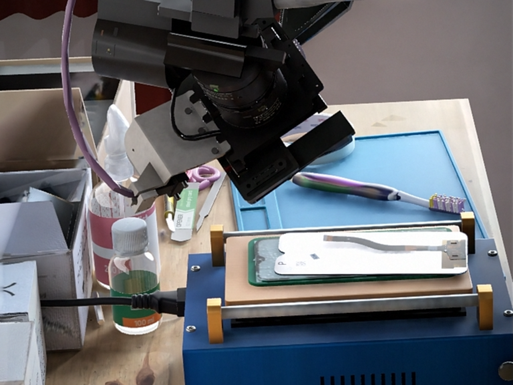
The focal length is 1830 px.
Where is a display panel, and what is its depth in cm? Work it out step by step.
Pixel: (355, 254)
Edges: (283, 253), (466, 253)
Apparent size = 466 − 283 = 183 px
Actual size ≈ 14.9 cm
Depth = focal length × actual size ÷ apparent size = 1830 × 14.9 ÷ 183 = 149.0 cm
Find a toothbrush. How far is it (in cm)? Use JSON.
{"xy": [326, 184], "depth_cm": 187.2}
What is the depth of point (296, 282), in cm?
146.5
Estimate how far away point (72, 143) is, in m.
1.744
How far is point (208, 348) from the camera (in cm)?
143.7
